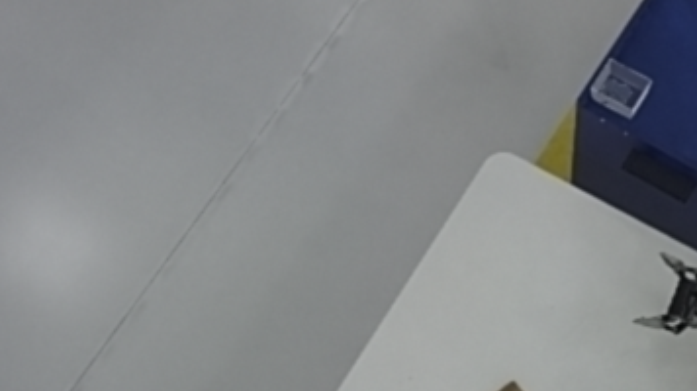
Prompt: Report the point-to-point distance between the point at x=558, y=284 and the clear plastic box at pixel x=633, y=83.
[a] 0.40 metres
[b] 0.66 metres
Response: [a] 0.40 metres

Prompt: How far off is the point at x=558, y=284 from whoever took this picture?
[a] 1.44 metres
[b] 2.60 metres
Response: [b] 2.60 metres

Prompt: How much distance separates the camera from the clear plastic box at pixel x=633, y=83?
[a] 2.56 metres
[b] 1.30 metres
Response: [a] 2.56 metres

